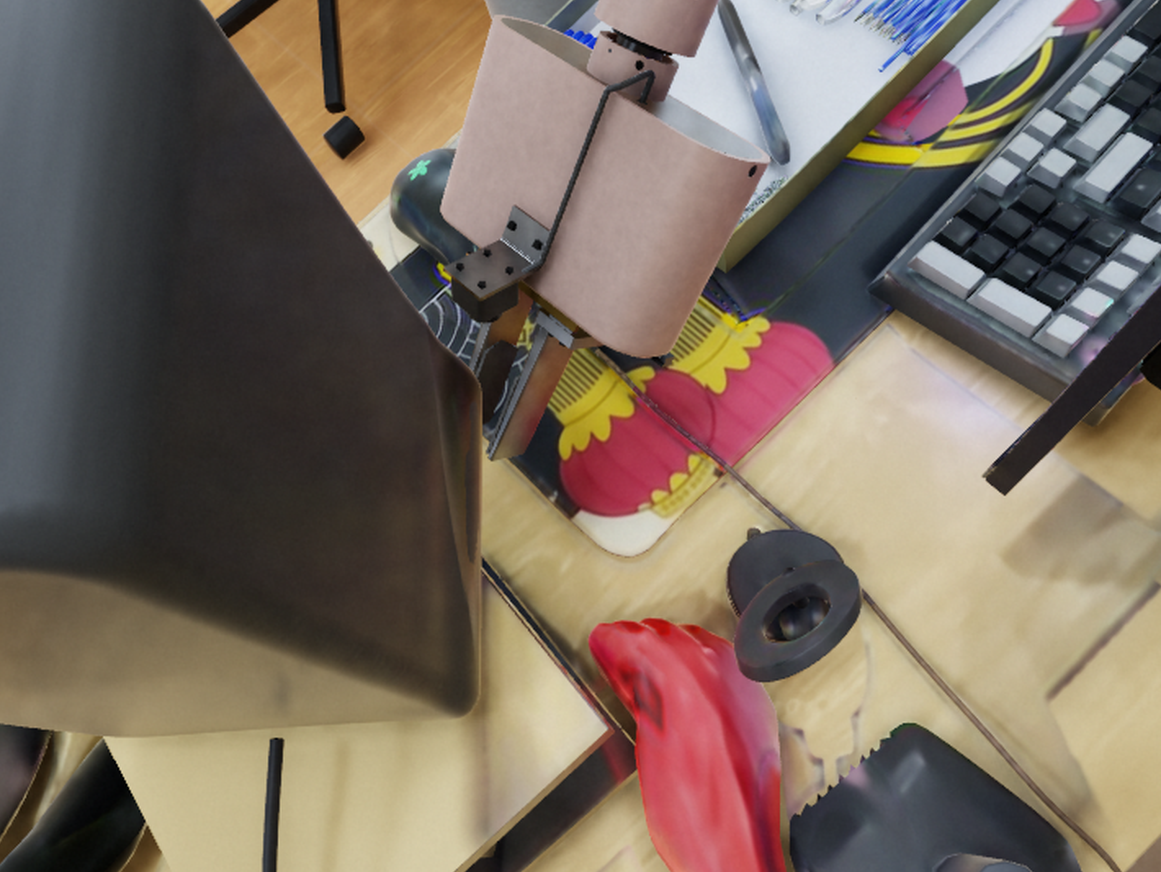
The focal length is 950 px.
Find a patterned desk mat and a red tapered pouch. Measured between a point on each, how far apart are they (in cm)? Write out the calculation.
Patterned desk mat: pixel (713, 383), depth ~ 55.1 cm
Red tapered pouch: pixel (708, 723), depth ~ 45.5 cm
Gap in the image plane ~ 17.5 cm
Depth gap = 55.1 - 45.5 = 9.6 cm
Distance = sqrt(gap in the image plane**2 + depth gap**2) = sqrt(17.5**2 + 9.6**2) = 20.0 cm
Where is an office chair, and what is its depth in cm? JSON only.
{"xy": [334, 74], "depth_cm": 160.5}
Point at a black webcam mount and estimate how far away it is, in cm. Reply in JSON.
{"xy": [797, 570], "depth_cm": 45.2}
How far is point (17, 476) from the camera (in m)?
0.169
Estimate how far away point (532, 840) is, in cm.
47.9
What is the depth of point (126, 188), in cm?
19.7
